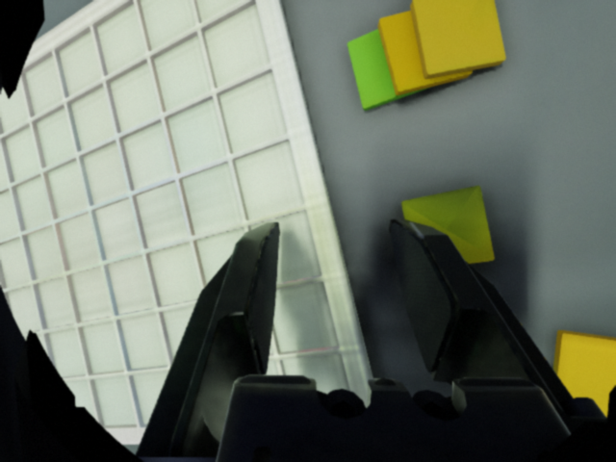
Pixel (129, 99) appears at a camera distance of 14.6 centimeters.
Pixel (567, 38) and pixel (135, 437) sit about 25.4 centimeters from each other.
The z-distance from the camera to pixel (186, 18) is 13.3 centimeters.
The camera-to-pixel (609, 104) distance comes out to 9.1 centimeters.
